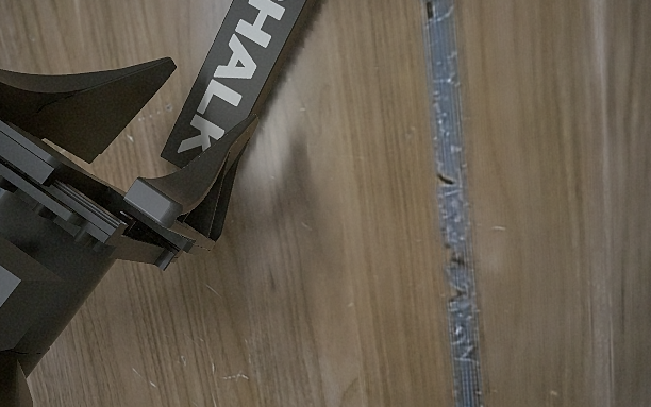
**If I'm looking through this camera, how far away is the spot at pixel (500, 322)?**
34.9 cm.

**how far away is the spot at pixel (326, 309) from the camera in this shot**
36.3 cm.

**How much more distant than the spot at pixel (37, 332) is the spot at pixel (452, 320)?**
14.2 cm.

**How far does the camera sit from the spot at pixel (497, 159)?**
33.1 cm.

